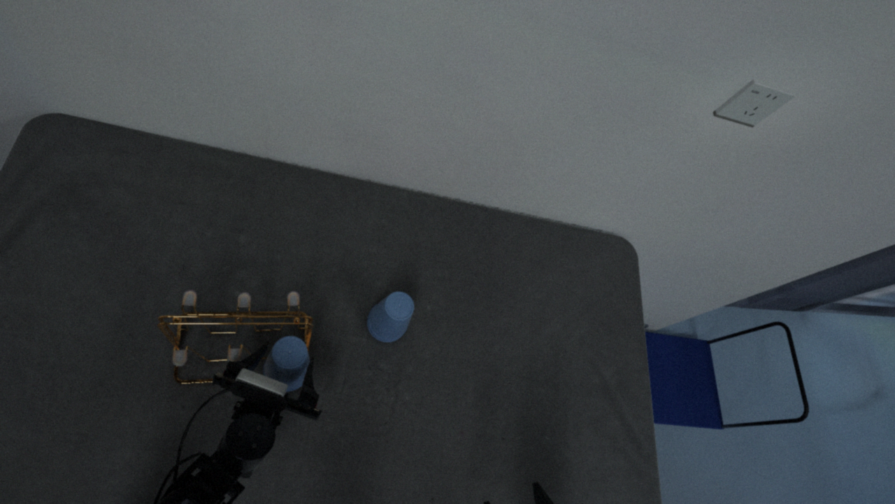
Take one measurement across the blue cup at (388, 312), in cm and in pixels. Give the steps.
Physical span ~ 8.0 cm
Edges: (378, 302), (406, 329)
Span in pixels = sqrt((406 - 378)**2 + (329 - 302)**2) = 39 px
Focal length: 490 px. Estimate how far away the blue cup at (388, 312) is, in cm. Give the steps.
Depth = focal length * physical span / span in pixels = 490 * 8.0 / 39 = 100.5 cm
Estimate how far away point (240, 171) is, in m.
1.068
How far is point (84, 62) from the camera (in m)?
0.869
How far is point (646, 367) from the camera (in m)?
1.186
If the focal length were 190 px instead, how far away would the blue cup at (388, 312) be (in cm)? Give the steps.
Depth = focal length * physical span / span in pixels = 190 * 8.0 / 39 = 39.0 cm
